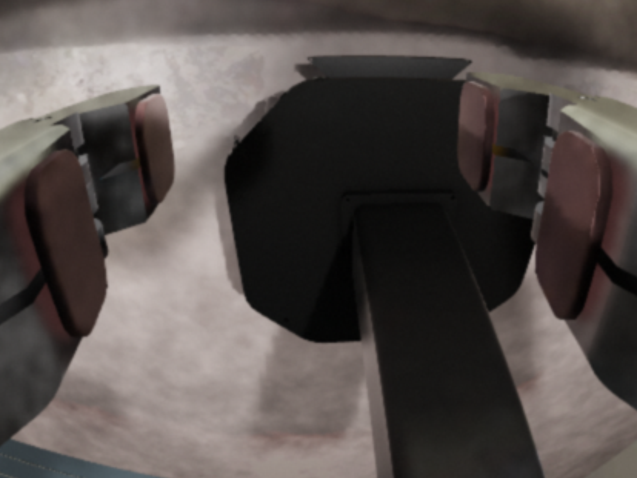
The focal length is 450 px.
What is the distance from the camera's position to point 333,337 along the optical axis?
0.872 meters

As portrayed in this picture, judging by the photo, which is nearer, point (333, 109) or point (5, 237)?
point (5, 237)

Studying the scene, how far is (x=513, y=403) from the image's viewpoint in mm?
393

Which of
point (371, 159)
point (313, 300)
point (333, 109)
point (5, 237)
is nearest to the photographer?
point (5, 237)

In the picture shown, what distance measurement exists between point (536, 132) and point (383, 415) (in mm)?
370

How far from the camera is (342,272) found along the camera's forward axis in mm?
753

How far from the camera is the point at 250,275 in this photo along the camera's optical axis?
0.767m

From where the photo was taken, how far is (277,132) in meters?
0.610

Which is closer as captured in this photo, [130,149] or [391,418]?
[130,149]

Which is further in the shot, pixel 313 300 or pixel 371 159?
pixel 313 300

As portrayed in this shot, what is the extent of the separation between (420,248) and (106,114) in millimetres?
522

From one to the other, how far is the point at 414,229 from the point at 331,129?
17.9 centimetres

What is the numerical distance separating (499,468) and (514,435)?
3.8 cm

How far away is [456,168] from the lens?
65.1 centimetres

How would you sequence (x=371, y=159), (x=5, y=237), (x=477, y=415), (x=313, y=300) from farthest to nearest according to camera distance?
(x=313, y=300) > (x=371, y=159) > (x=477, y=415) > (x=5, y=237)

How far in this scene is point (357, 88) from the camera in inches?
22.60

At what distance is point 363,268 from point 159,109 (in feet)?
1.536

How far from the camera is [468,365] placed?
0.434 m

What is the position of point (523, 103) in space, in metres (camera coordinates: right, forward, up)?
(0.050, 0.101, 0.034)

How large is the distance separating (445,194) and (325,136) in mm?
202

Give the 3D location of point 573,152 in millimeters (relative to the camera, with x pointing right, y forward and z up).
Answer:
(40, 63, 14)

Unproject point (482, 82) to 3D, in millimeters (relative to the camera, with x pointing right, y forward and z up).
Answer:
(46, 118, 45)

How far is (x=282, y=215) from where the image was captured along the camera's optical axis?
69.4cm
